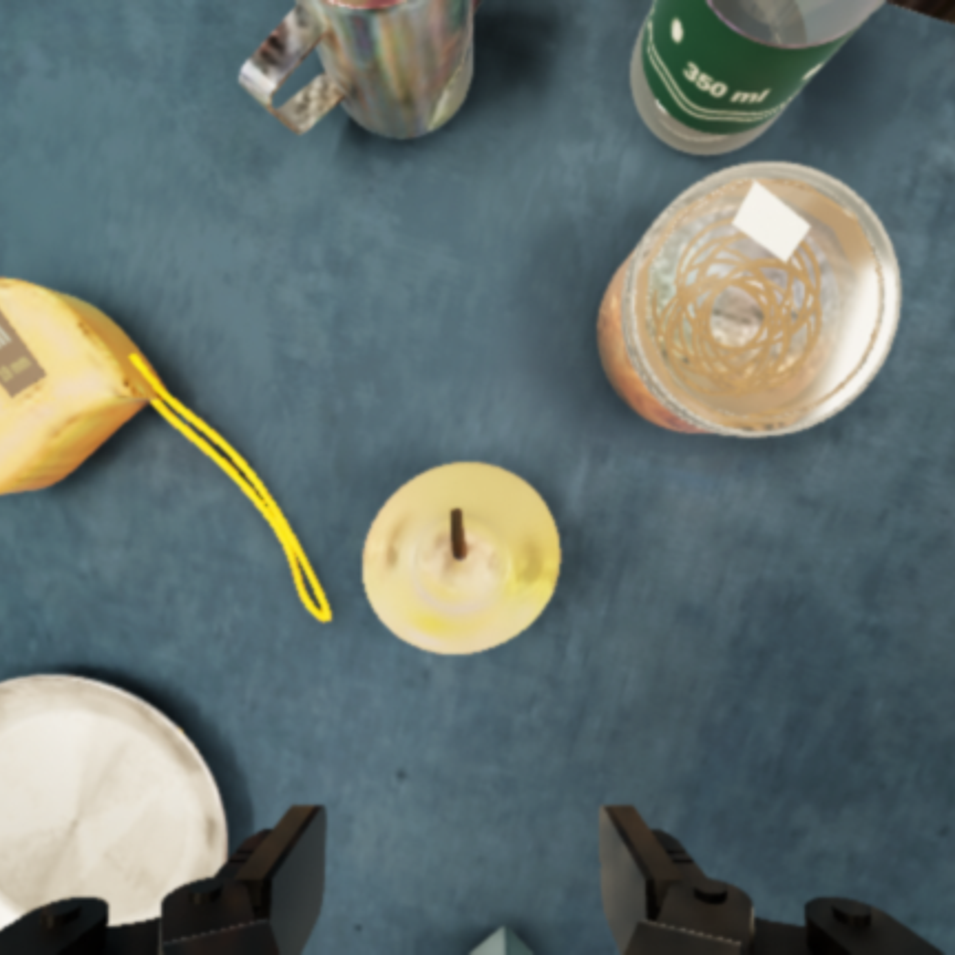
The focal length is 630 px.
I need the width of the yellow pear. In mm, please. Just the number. 67
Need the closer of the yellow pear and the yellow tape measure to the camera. yellow pear
